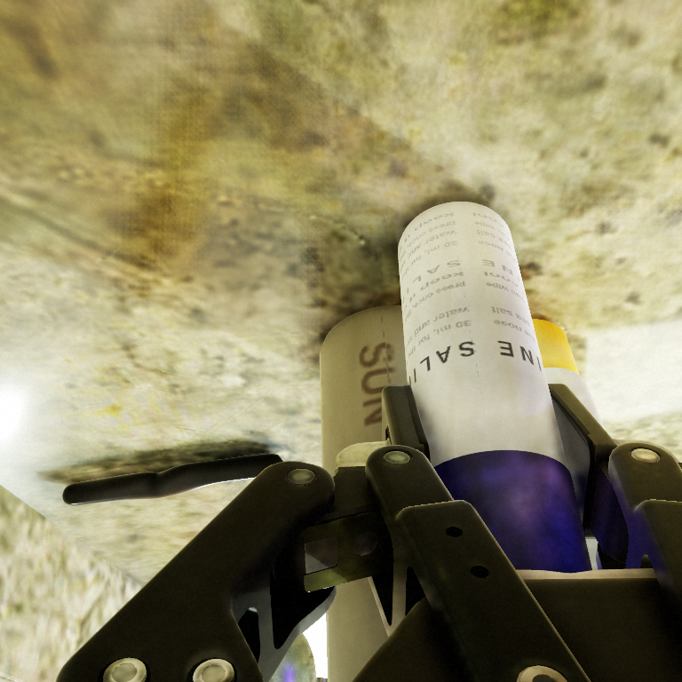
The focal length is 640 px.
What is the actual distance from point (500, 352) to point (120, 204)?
0.386 feet

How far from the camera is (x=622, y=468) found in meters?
0.118

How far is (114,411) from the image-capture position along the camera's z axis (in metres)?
0.272

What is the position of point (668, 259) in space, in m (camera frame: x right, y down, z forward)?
(0.107, -0.027, 0.210)

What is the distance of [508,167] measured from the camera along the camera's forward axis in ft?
0.598

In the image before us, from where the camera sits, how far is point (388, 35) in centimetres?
15.4

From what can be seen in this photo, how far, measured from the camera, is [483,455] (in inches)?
5.29

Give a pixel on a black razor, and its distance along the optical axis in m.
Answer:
(123, 485), 0.304 m

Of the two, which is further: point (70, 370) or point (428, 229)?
point (70, 370)

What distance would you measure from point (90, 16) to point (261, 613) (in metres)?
0.135

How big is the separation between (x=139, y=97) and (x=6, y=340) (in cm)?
11.8

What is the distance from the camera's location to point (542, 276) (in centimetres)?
21.5

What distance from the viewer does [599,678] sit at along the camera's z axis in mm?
77

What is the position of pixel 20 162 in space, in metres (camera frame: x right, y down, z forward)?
(-0.089, -0.049, 0.179)

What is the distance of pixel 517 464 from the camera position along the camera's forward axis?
13.2cm

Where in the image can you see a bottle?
(459,262)

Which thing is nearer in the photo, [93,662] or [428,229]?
[93,662]

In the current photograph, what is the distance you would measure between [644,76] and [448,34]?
0.171ft

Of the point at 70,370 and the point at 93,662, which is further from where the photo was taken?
the point at 70,370
